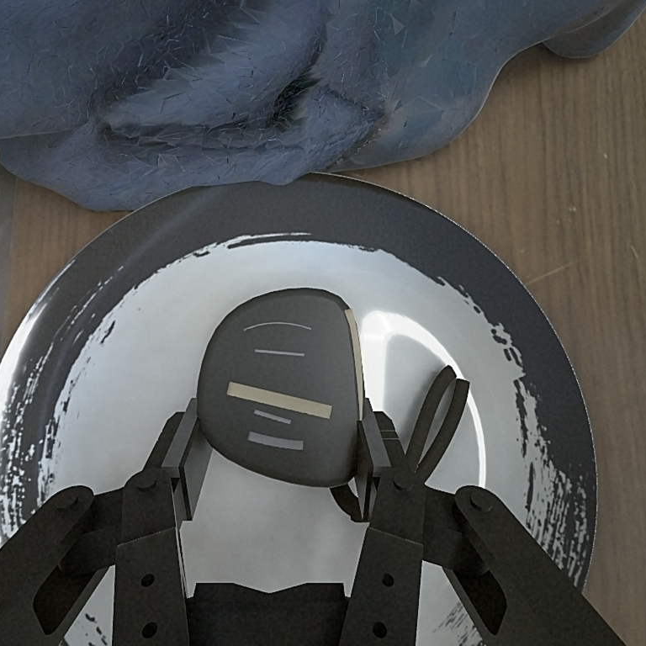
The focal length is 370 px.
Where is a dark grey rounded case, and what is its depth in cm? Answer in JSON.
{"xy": [300, 389], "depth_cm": 12.7}
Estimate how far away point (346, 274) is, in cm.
17.9
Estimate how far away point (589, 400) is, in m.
0.177
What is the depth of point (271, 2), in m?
0.128
